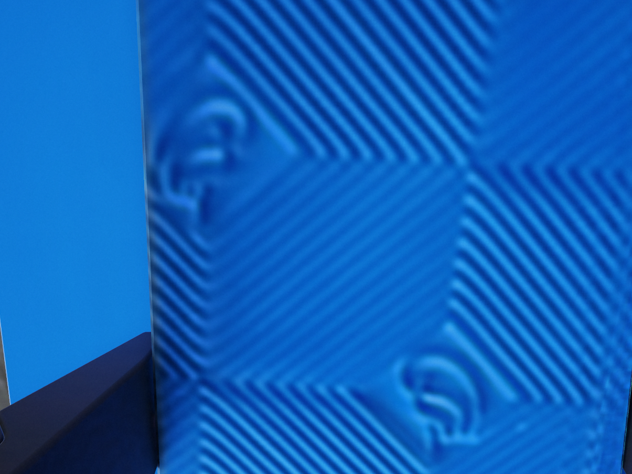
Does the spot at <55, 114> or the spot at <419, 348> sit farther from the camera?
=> the spot at <55, 114>
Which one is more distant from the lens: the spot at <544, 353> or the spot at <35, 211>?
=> the spot at <35, 211>
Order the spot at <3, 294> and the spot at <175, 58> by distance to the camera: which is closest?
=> the spot at <175, 58>
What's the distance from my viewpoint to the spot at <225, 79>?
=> 80 millimeters
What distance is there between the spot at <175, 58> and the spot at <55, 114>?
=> 86 millimeters
